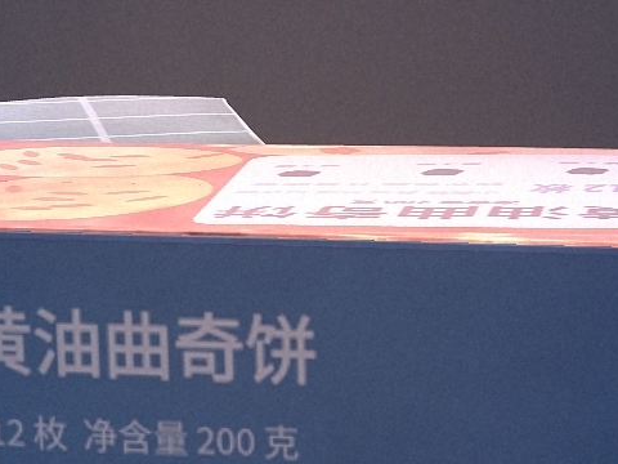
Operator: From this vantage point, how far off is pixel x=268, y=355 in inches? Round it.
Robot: 20 inches
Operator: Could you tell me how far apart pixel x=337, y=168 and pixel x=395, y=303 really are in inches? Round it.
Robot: 3 inches
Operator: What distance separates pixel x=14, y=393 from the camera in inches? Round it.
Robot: 20 inches
